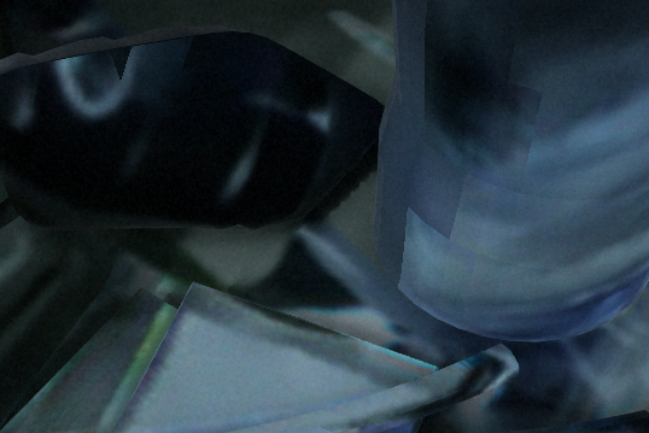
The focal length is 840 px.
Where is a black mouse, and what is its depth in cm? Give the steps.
Location: (218, 165)
Edges: (182, 25), (182, 227)
Span in pixels = 227 - 25 = 202 px
Real span: about 4.0 cm
Distance = focal length * real span / span in pixels = 840 * 4.0 / 202 = 16.6 cm
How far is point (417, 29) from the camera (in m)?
0.126
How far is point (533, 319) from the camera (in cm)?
15.9
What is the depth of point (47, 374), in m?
0.175
